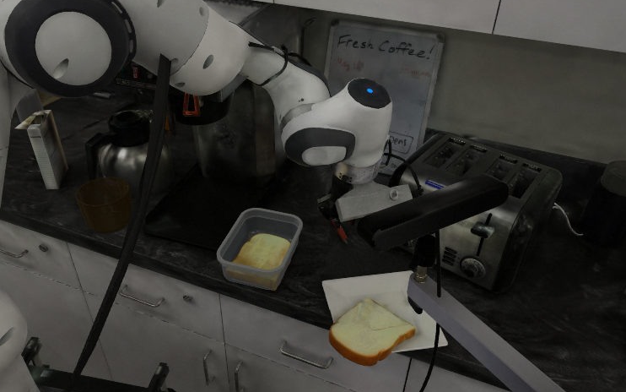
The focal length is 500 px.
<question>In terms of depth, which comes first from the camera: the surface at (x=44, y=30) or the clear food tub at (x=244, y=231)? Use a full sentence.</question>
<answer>Of the clear food tub at (x=244, y=231) and the surface at (x=44, y=30), the one nearer the lens is the surface at (x=44, y=30).</answer>
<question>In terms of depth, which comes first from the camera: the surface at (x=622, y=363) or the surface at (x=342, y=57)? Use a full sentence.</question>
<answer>Of the surface at (x=342, y=57) and the surface at (x=622, y=363), the one nearer the lens is the surface at (x=622, y=363).</answer>
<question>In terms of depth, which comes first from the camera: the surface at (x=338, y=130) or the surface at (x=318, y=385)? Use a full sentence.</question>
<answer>Of the surface at (x=318, y=385) and the surface at (x=338, y=130), the one nearer the lens is the surface at (x=338, y=130).</answer>
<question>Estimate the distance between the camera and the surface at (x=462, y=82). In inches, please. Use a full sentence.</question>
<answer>The camera is separated from the surface at (x=462, y=82) by 47.7 inches.</answer>
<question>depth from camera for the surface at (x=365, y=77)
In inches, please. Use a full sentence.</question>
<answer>The surface at (x=365, y=77) has a depth from the camera of 49.6 inches.</answer>
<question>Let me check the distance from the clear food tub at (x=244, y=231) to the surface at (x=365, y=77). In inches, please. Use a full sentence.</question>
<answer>The estimated distance from the surface at (x=365, y=77) to the clear food tub at (x=244, y=231) is 19.8 inches.</answer>
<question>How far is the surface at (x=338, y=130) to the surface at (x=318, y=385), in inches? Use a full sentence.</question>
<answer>In the real scene, the surface at (x=338, y=130) and the surface at (x=318, y=385) are separated by 23.0 inches, point to point.</answer>
